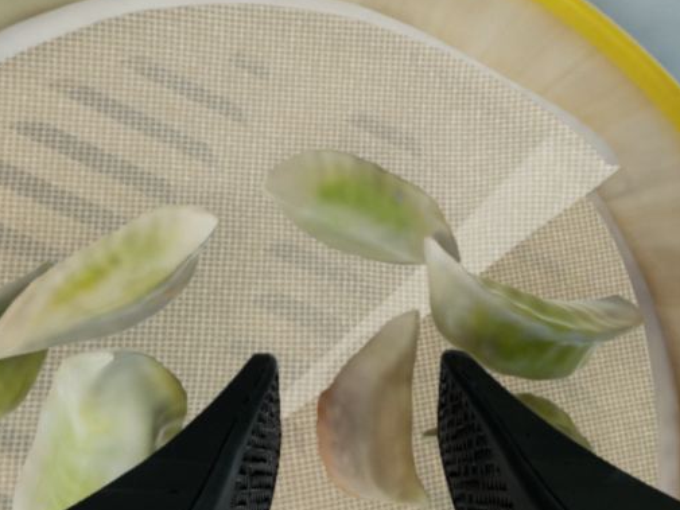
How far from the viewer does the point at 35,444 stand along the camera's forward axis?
114 millimetres

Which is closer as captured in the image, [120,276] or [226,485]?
[226,485]

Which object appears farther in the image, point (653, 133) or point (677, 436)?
point (677, 436)

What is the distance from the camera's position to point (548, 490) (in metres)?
0.06

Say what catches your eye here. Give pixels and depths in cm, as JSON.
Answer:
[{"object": "pale green dumpling", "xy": [108, 294], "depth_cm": 10.6}, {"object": "tan dumpling", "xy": [349, 425], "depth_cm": 11.2}]

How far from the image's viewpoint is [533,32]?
103 mm

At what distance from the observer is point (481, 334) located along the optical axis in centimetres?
11.9

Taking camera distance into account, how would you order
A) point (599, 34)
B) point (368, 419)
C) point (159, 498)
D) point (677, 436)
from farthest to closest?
point (677, 436), point (368, 419), point (599, 34), point (159, 498)

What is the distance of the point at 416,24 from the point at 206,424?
0.347 feet

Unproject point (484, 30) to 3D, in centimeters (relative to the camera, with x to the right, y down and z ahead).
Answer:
(3.5, -5.5, 11.2)

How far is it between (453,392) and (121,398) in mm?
66

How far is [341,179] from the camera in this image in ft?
0.38

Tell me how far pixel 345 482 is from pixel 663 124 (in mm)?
108

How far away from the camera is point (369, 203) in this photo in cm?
11.5

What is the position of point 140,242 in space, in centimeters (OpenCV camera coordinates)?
(-4.6, -0.3, 11.3)

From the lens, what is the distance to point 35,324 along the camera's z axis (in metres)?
0.10

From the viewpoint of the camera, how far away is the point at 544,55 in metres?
0.11
